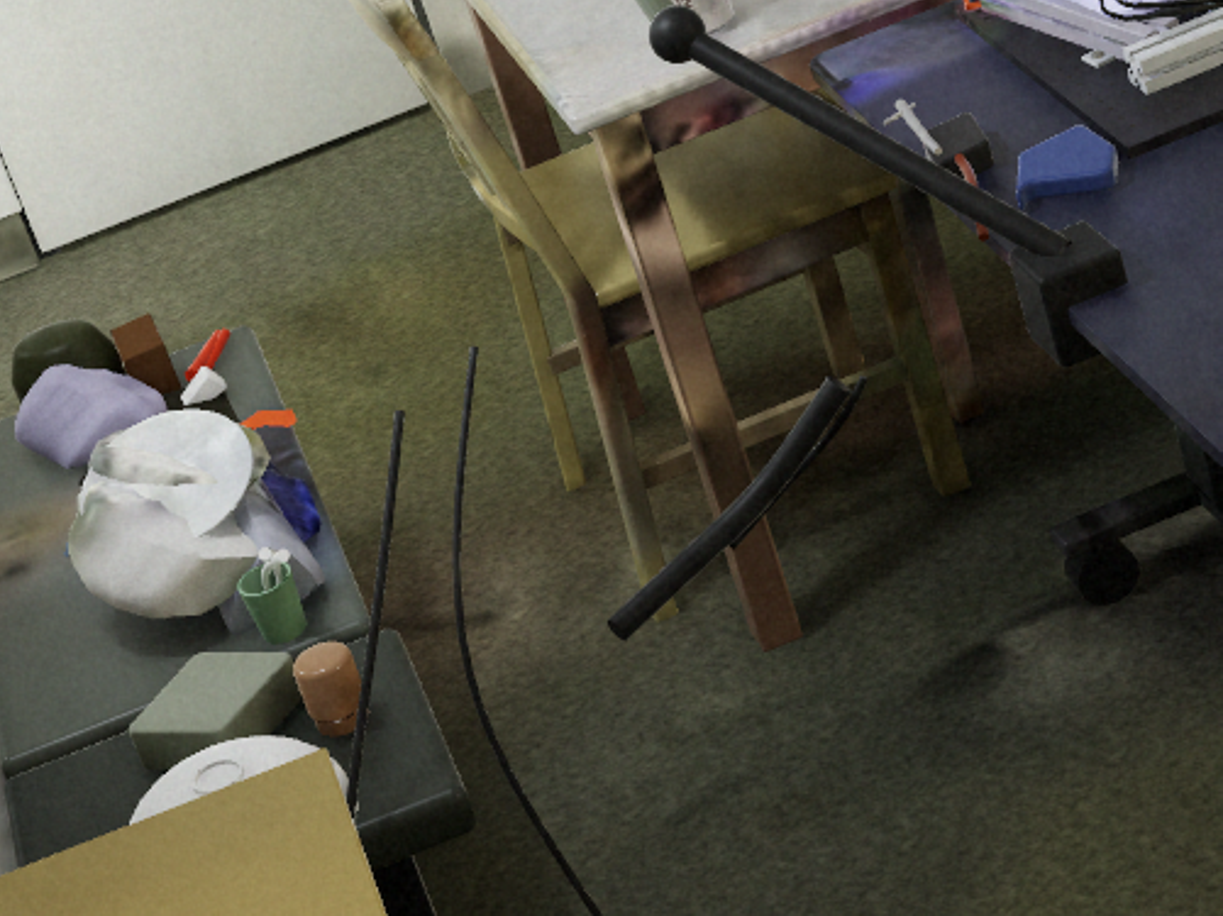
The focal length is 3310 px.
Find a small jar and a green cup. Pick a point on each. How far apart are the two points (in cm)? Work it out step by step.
Small jar: at (323, 687), depth ≈ 320.6 cm
Green cup: at (281, 624), depth ≈ 340.6 cm
Offset across the image ≈ 6.6 cm
Depth offset = 340.6 − 320.6 = 20.0 cm
Straight-line distance = √(offset across the image² + depth offset²) = √(6.6² + 20.0²) = 21.1 cm
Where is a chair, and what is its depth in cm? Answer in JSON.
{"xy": [589, 262], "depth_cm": 395.0}
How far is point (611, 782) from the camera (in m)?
3.811
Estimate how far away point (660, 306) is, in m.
3.726
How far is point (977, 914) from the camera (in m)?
3.413
